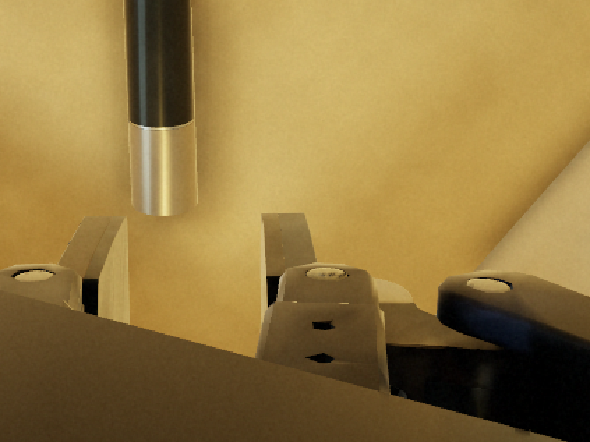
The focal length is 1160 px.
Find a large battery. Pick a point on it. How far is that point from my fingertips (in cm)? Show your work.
Where the fingertips would meet: at (195, 275), depth ≈ 18.7 cm
Large battery: at (152, 123), depth ≈ 24.3 cm
Forward = object depth - fingertip depth = 24.3 - 18.7 = 5.6 cm
Right of the fingertips ≈ -1.1 cm
Down from the fingertips ≈ -2.2 cm
Total distance = √(forward² + right² + down²) = √(5.6² + (-1.1)² + (-2.2)²) = 6.1 cm
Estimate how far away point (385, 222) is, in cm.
26.4
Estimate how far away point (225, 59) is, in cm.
25.5
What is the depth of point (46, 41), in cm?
25.4
